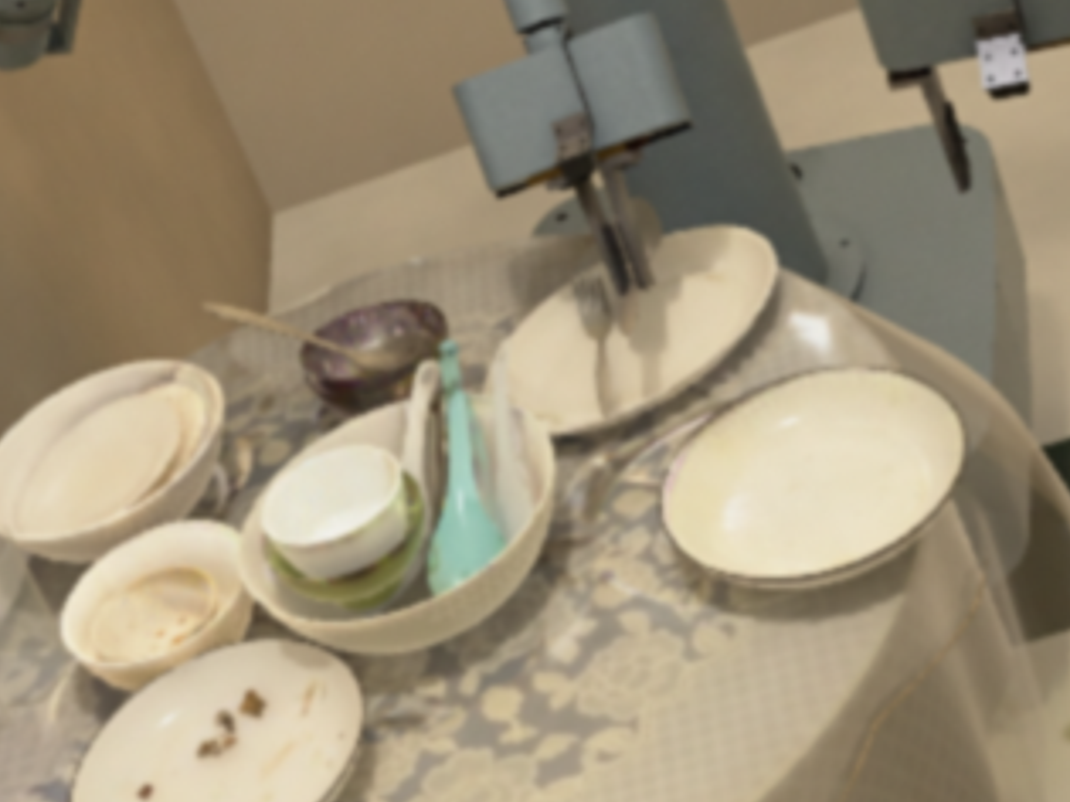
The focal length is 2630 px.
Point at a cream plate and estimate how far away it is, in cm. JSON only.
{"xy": [799, 440], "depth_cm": 177.7}
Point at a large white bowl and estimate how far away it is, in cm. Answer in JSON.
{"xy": [161, 511], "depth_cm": 188.9}
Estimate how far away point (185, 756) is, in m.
1.73
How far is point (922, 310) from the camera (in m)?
2.46
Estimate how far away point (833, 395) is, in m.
1.78
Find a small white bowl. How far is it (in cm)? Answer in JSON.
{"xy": [344, 491], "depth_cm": 182.5}
